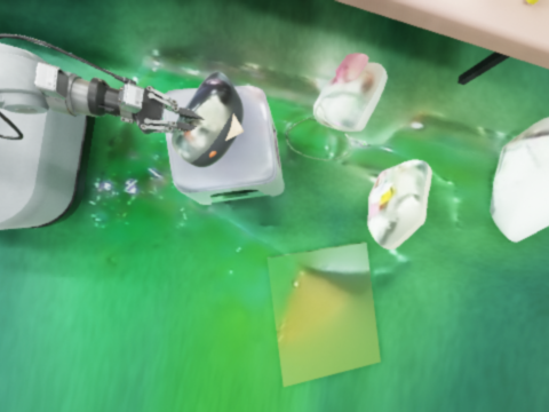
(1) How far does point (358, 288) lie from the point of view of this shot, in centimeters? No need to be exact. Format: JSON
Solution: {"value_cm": 114}
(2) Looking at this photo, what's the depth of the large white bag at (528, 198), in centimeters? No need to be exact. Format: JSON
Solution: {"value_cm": 100}
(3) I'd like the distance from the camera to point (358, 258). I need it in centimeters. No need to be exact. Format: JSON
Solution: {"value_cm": 114}
